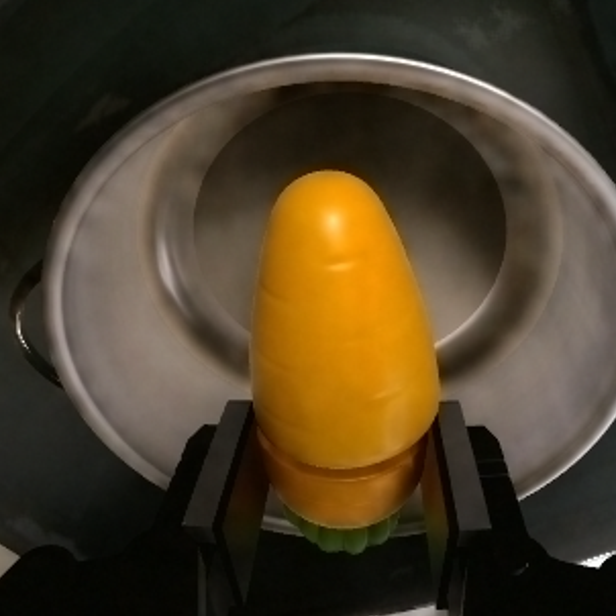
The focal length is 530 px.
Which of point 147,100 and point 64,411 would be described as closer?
point 147,100

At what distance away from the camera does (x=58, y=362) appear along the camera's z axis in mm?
103

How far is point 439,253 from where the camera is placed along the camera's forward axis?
140mm

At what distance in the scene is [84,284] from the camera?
0.105 m

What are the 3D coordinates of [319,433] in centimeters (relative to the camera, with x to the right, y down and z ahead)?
(0.2, 2.1, 8.7)

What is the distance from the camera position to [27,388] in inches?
6.17

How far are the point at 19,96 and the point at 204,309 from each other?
0.085 m

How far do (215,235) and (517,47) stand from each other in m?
0.090

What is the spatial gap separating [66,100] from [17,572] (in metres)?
0.101

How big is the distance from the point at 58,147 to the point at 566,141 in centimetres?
12.0

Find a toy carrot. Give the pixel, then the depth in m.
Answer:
(345,260), 0.076 m

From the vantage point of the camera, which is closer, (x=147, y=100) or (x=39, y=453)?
(x=147, y=100)

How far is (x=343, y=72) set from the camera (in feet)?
0.217

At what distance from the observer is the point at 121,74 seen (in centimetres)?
11.3

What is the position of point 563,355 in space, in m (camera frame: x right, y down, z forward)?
(0.064, 0.011, 0.121)

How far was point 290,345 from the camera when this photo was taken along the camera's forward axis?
0.269 ft

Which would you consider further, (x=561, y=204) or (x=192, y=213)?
(x=192, y=213)

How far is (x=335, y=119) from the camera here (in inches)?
4.76
